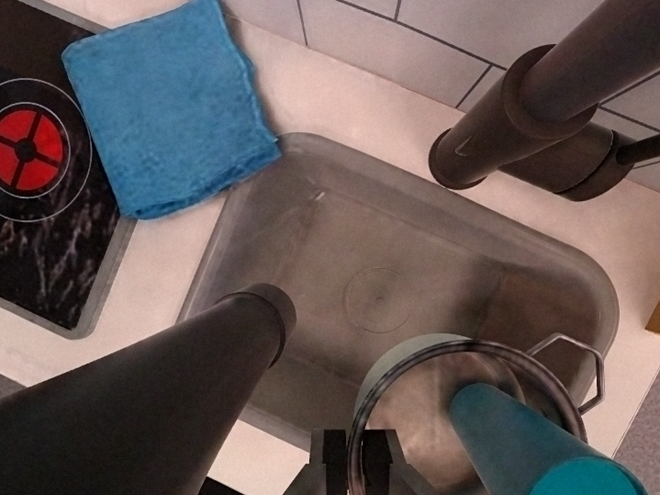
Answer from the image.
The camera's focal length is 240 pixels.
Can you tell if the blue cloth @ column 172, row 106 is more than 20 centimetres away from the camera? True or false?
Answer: False
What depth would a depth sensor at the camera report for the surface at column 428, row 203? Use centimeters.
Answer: 14.6 centimetres
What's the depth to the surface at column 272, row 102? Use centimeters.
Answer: 15.4 centimetres
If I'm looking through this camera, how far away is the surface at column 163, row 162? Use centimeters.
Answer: 14.7 centimetres
